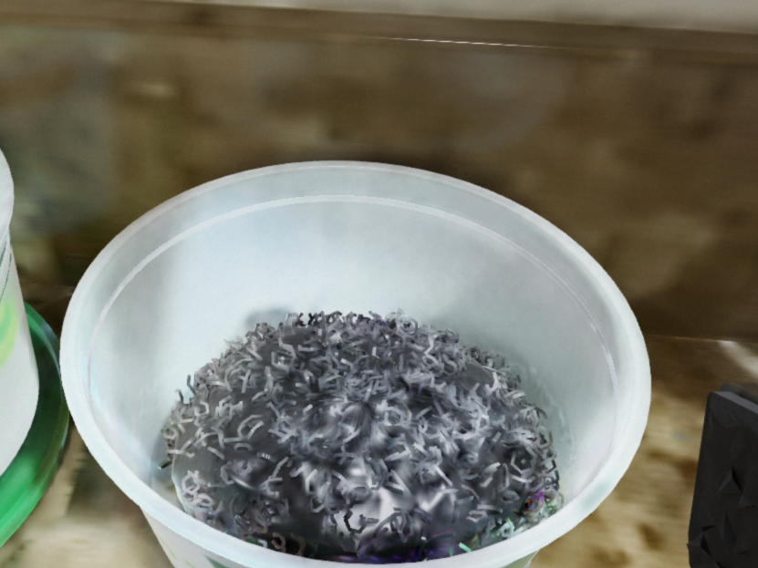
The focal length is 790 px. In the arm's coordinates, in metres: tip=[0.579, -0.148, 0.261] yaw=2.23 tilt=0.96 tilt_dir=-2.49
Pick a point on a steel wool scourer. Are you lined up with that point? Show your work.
Steel wool scourer: pixel (394, 443)
Where the gripper would land if lowered vertically: below the image
Gap right in the image ≈ 0.021 m
Gap up in the image ≈ 0.038 m
Image right, in the arm's axes = (cos(yaw), sin(yaw)) = (cos(2.23), sin(2.23)) = (-0.612, 0.790)
Image up, in the arm's axes = (-sin(yaw), cos(yaw)) = (-0.790, -0.612)
Move = gap right * image right + gap up * image up = 0.021 * (-0.612, 0.790) + 0.038 * (-0.790, -0.612) = (-0.043, -0.007) m
Goal = tip + move = (0.579, -0.148) + (-0.043, -0.007) = (0.536, -0.155) m
Length of the move = sqrt((-0.043)^2 + (-0.007)^2) = 0.044 m
Lined up (within 0.02 m)? 0.044 >= 0.02, so no
